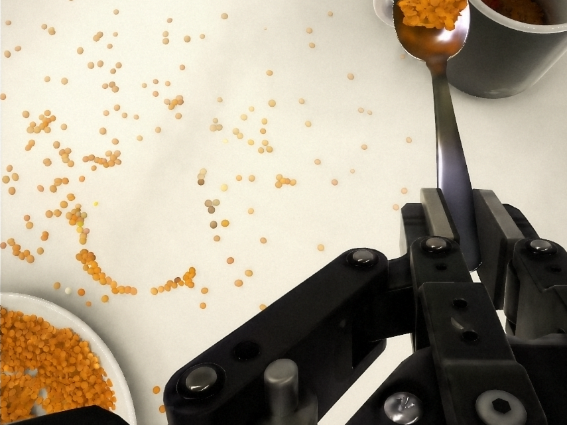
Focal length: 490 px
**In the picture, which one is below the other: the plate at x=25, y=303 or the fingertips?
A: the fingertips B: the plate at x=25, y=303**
B: the plate at x=25, y=303

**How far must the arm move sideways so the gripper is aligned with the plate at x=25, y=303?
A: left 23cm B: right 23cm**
A: left 23cm

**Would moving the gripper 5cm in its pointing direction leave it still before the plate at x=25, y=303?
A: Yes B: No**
A: Yes

